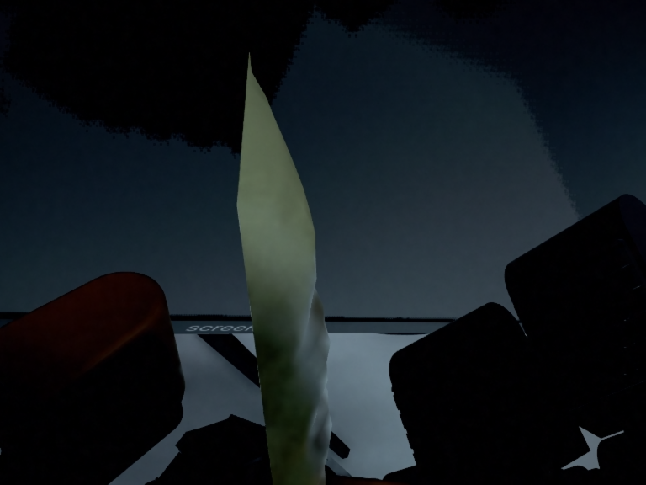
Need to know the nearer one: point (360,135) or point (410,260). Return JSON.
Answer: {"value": "point (360,135)"}
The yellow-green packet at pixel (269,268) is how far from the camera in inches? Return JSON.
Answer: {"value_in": 4.7}
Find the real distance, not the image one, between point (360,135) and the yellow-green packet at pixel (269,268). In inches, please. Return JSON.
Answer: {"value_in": 5.8}
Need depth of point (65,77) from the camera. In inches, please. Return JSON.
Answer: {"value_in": 7.6}
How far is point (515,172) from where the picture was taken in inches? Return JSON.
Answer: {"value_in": 12.6}
